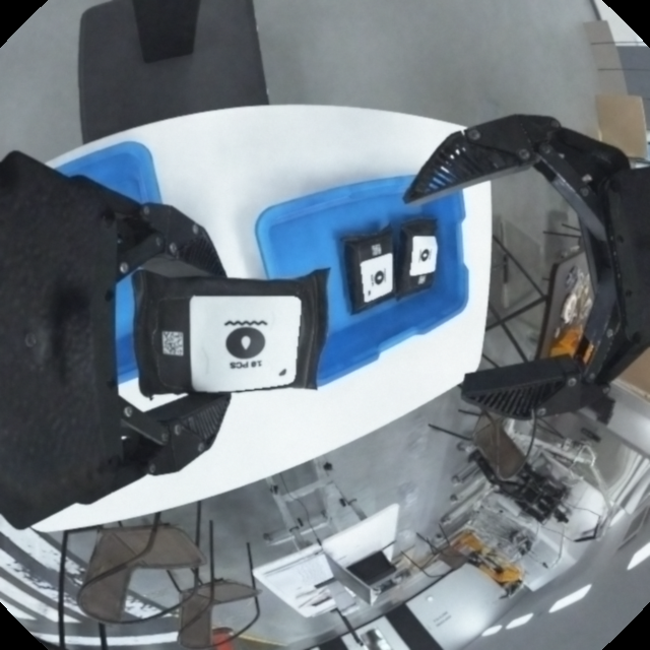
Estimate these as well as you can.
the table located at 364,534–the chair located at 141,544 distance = 0.956m
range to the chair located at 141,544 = 0.843m
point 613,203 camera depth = 0.071m
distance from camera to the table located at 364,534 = 0.912m
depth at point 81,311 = 0.055m
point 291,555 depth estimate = 0.782m
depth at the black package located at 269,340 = 0.167m
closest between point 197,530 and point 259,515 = Point 197,530
